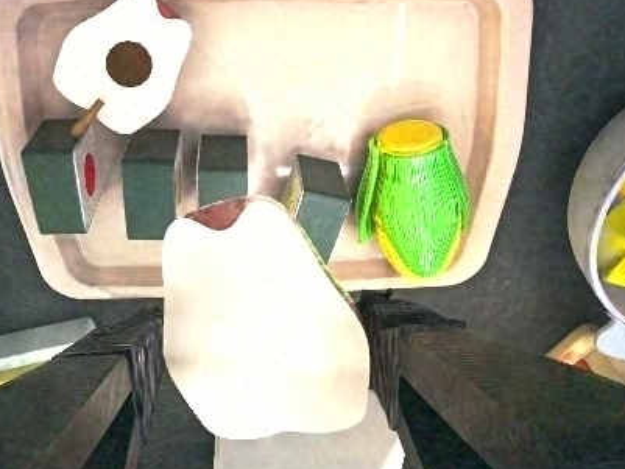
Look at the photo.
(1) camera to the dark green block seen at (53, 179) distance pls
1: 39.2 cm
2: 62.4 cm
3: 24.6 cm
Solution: 3
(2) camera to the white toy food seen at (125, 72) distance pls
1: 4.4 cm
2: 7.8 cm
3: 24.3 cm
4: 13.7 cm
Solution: 3
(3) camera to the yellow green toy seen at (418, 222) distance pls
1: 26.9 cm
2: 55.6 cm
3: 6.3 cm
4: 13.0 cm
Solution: 1
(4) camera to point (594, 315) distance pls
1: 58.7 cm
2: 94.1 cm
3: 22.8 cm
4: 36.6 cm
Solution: 4
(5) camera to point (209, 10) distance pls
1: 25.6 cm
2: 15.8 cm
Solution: 1
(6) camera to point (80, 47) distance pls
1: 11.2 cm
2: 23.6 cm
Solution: 2
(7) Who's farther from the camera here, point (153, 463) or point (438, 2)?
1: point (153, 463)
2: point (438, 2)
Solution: 1
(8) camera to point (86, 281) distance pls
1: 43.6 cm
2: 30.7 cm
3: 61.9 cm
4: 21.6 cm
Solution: 2
